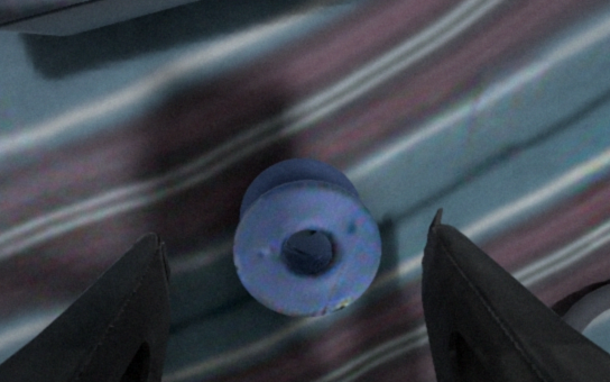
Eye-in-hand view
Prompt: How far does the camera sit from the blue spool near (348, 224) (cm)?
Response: The depth is 10.3 centimeters.

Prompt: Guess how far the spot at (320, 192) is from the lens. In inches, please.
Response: It's 4.0 inches away.

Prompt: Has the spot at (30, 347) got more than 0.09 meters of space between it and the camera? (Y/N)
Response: N

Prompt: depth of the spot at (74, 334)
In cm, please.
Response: Somewhere near 6.3 centimeters.

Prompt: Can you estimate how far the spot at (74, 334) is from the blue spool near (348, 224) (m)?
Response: 0.056 meters

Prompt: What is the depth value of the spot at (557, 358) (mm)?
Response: It's about 58 millimeters away.

